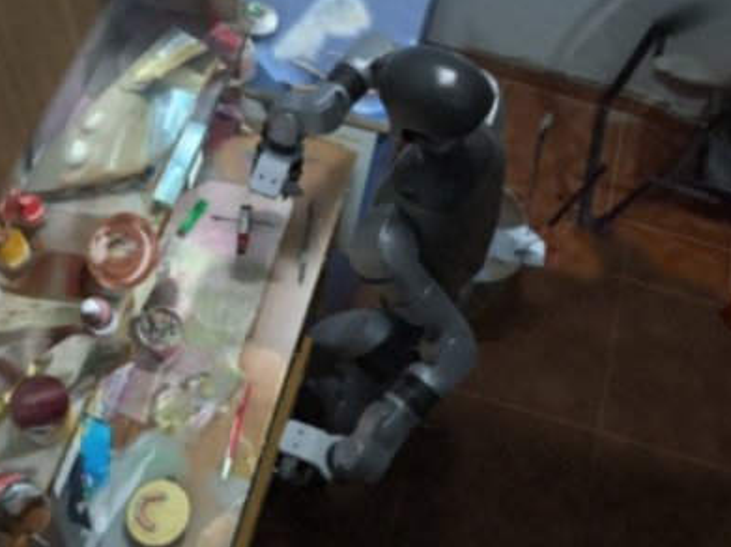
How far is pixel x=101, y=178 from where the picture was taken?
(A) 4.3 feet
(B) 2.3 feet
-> (A) 4.3 feet
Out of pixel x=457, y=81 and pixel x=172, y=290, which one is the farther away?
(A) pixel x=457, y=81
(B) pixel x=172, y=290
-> (B) pixel x=172, y=290
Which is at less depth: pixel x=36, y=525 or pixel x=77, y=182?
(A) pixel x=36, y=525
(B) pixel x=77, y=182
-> (A) pixel x=36, y=525
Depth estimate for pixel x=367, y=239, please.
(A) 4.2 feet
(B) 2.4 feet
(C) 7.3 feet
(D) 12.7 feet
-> (A) 4.2 feet
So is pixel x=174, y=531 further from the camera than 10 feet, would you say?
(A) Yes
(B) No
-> (B) No
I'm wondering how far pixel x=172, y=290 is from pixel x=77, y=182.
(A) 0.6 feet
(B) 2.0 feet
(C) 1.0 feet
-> (C) 1.0 feet
